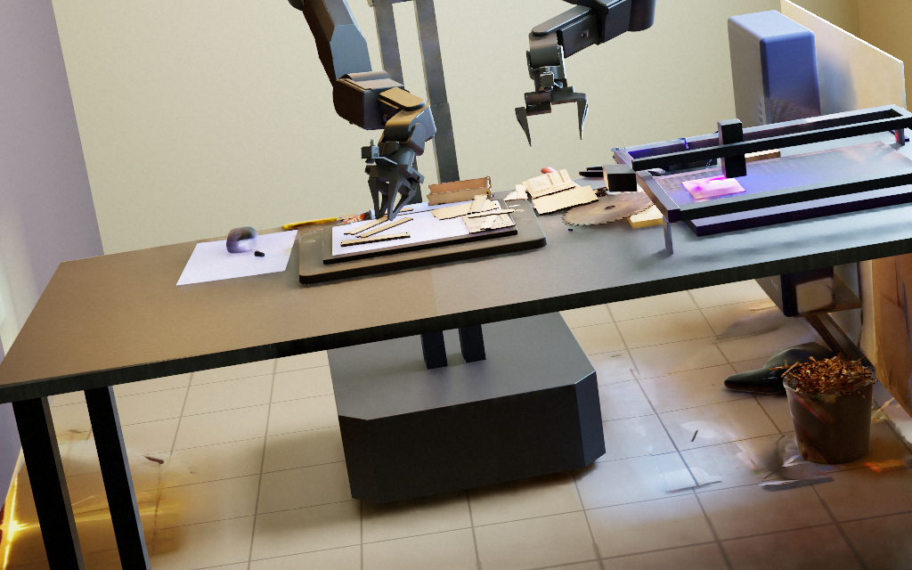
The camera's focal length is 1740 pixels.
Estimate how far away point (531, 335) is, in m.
4.335
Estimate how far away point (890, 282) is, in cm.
390.7
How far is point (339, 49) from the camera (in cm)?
368.8
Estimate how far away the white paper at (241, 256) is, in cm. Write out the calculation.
Real size ≈ 21.1 cm
Opposite edges: (186, 264), (291, 250)
Size in pixels = sqrt((291 - 186)^2 + (264 - 250)^2) = 106 px
Distance from the camera = focal length * real size / size in pixels = 1740 * 21.1 / 106 = 346.4 cm
